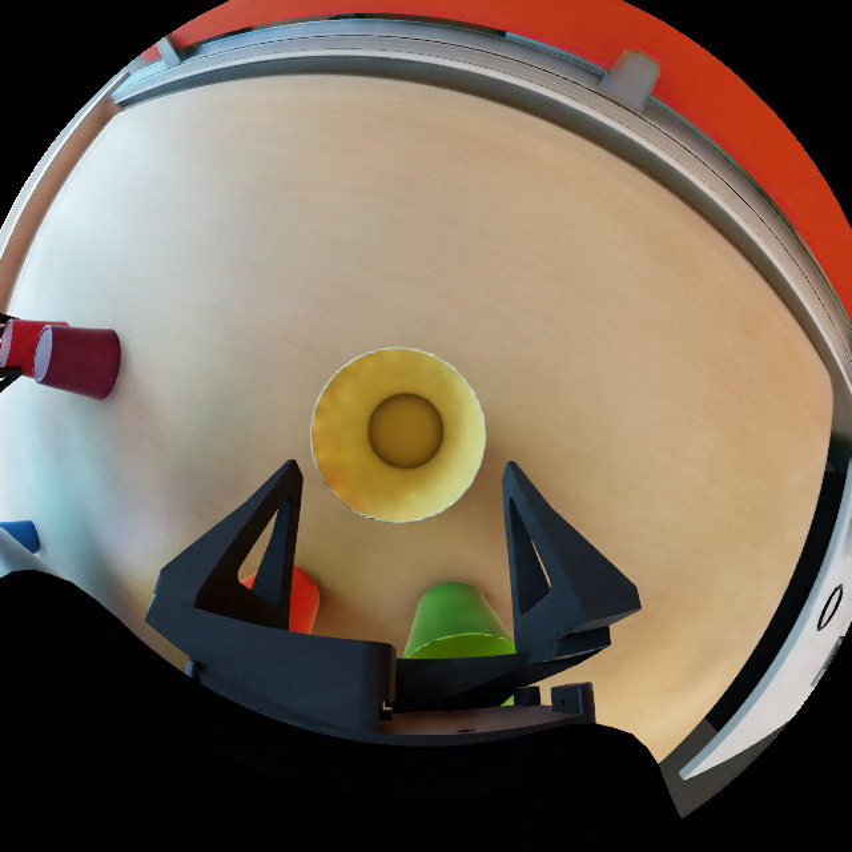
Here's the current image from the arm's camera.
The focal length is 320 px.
1. The purple plastic cup at (89, 372): how far in front of the fingers, along the direction the hand points?
7.8 cm.
2. How much does the wrist need to advance for the fingertips to be even with the yellow plastic cup at (394, 458)?
5.4 cm.
3. Distance, please: fingertips to pixel (747, 396).
36.9 cm.
4. From the tips of the fingers, how far forward along the approach axis is pixel (658, 400)?
8.9 cm.
5. How distant is pixel (195, 329) from the gripper fingertips?
22.2 cm.
